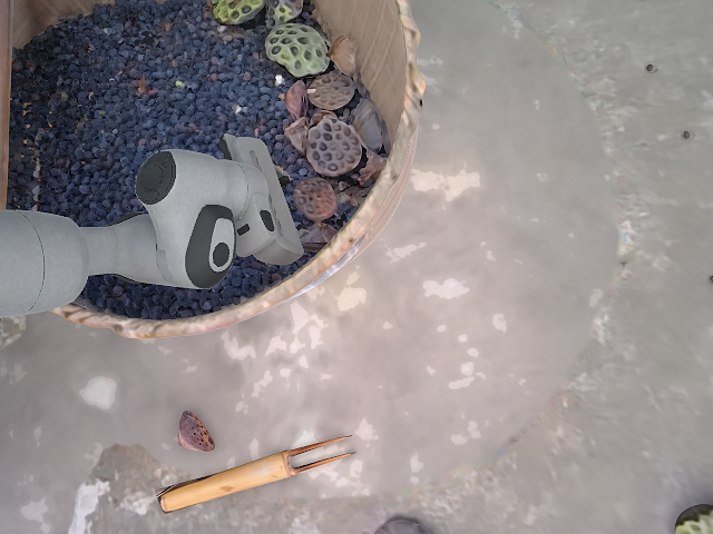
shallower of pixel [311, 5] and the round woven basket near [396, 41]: the round woven basket near [396, 41]
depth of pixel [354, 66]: 4.1 ft
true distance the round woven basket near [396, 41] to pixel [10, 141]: 2.0 ft
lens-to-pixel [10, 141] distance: 3.8 ft
